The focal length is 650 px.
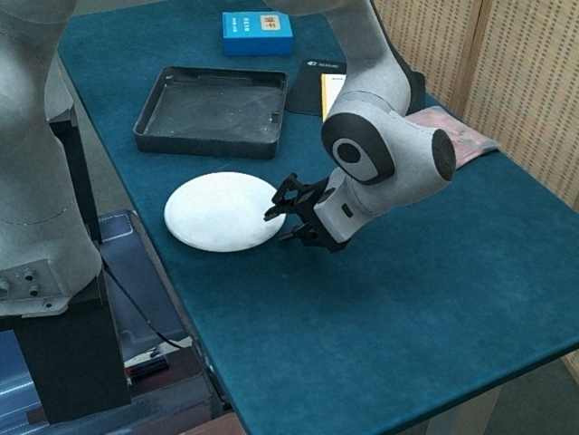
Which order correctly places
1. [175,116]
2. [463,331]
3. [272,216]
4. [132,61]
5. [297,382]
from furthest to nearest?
[132,61] > [175,116] > [272,216] > [463,331] > [297,382]

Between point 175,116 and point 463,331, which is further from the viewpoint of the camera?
point 175,116

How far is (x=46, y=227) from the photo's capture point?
887 mm

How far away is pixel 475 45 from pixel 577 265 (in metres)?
0.902

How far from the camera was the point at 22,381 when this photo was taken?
4.196 ft

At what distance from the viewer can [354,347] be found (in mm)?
931

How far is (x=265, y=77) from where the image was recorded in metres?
1.454

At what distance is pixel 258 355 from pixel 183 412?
46.4 cm

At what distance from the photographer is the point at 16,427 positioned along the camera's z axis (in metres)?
1.190

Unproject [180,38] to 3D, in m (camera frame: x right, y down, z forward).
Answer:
(-0.275, -0.451, 1.652)

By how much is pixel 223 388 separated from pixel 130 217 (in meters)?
0.838

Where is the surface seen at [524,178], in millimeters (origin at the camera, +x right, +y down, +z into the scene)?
(447, -73, 1245)

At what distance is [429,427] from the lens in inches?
42.19

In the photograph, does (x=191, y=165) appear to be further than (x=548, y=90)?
No

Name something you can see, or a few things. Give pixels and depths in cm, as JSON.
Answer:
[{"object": "white plate", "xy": [233, 202], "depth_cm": 116.5}, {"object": "blue cookie box", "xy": [273, 26], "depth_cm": 160.2}, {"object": "black tray", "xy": [219, 128], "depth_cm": 133.8}]

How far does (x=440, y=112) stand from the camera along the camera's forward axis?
54.49 inches

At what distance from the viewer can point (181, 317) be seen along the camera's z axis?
143.0cm

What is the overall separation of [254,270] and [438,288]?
290 mm
